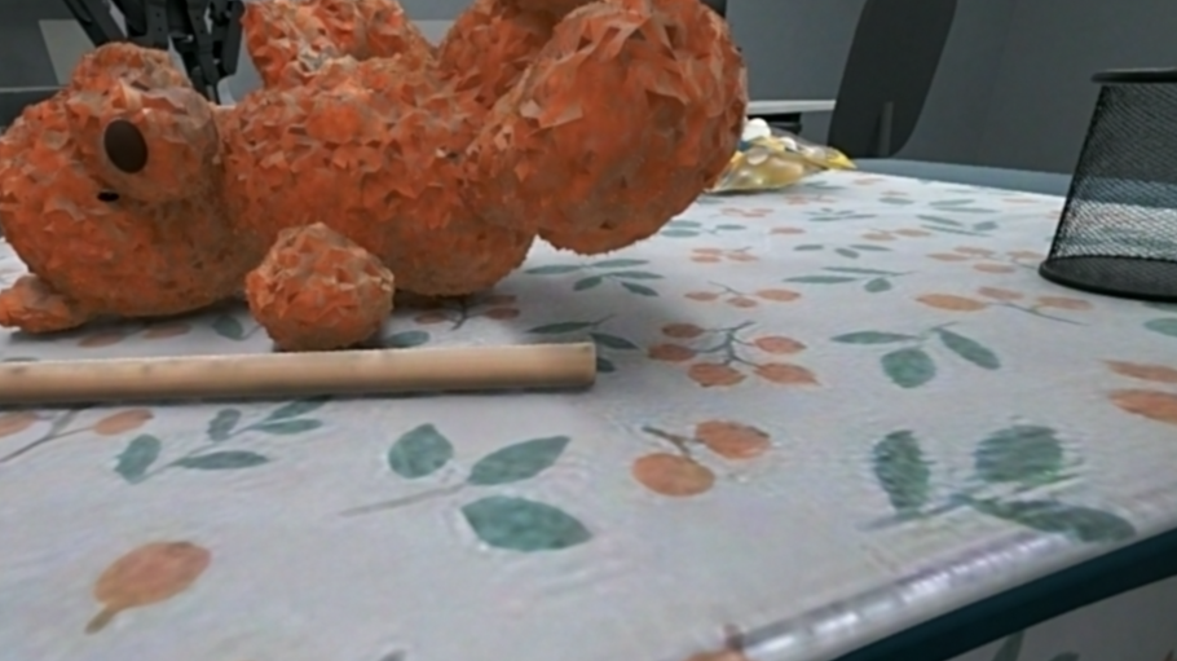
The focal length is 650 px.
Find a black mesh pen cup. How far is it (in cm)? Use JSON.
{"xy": [1109, 282], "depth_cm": 32.4}
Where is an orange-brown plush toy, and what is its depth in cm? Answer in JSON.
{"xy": [139, 183], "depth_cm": 27.9}
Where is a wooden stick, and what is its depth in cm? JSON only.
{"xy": [327, 378], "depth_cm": 23.8}
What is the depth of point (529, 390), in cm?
24.4
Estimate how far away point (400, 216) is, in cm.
29.1
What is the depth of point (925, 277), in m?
0.359
